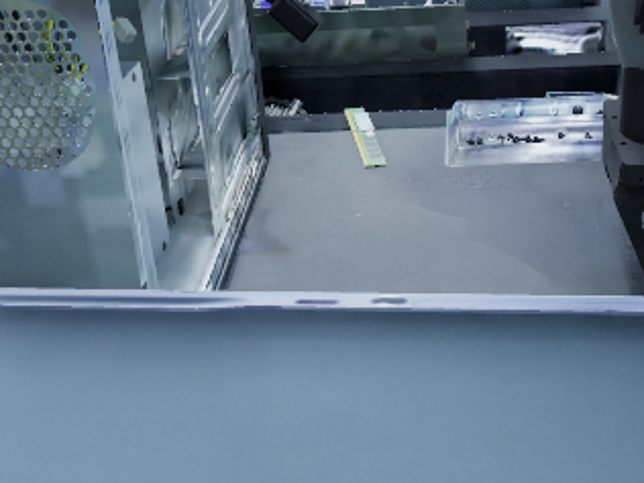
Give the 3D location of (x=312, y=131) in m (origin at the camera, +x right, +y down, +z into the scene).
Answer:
(-0.008, -0.100, 1.030)

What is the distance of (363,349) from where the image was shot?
31.4cm

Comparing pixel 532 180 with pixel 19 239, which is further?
pixel 532 180

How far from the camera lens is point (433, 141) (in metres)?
0.97

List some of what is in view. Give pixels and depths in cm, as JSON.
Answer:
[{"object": "green memory stick", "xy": [353, 117], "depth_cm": 102.5}, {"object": "clear plastic parts tray", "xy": [555, 113], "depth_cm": 99.1}]

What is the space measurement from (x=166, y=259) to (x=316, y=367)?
499 mm

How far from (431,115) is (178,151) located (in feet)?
0.90

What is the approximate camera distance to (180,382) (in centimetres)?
32.6

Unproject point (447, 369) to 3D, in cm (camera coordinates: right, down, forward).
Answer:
(3.4, 3.5, 31.2)

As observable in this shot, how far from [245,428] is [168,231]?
503 millimetres

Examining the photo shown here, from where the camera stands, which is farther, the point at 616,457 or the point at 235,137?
the point at 235,137

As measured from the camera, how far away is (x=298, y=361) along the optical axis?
1.045ft

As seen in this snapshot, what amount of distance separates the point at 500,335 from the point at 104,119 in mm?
304

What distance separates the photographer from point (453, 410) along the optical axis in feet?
1.03

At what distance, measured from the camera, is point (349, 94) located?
115.5 centimetres

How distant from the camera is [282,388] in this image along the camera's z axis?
32.1 centimetres

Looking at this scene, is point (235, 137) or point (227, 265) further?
point (235, 137)

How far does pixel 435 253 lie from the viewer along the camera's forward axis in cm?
79.7
